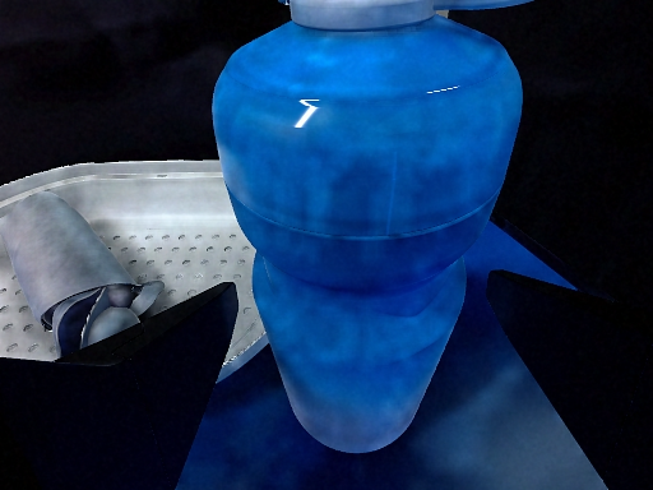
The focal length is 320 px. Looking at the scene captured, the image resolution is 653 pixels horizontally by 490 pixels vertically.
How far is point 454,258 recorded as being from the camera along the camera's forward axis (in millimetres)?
71

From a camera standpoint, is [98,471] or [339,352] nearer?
[98,471]

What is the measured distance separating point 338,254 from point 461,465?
0.553 feet

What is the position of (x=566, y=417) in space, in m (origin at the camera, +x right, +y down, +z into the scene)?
(0.059, 0.042, 0.079)

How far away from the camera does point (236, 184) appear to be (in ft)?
0.21

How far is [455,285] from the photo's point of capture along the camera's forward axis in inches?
3.72

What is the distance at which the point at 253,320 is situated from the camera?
0.757ft

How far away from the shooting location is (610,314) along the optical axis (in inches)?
2.67

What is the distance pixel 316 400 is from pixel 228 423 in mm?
101

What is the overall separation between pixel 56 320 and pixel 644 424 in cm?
25.8

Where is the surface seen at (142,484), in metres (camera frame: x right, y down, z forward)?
(-0.036, 0.047, 0.063)

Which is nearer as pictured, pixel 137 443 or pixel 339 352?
pixel 137 443

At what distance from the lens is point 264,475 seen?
0.552 feet

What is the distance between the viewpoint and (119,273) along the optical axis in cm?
21.7

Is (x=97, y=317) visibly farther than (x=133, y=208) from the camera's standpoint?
No

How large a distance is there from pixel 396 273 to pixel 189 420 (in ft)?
0.20

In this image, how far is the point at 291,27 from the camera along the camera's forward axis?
0.06 metres

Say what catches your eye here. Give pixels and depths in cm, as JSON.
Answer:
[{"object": "blue water bottle", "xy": [336, 292], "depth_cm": 7.7}]
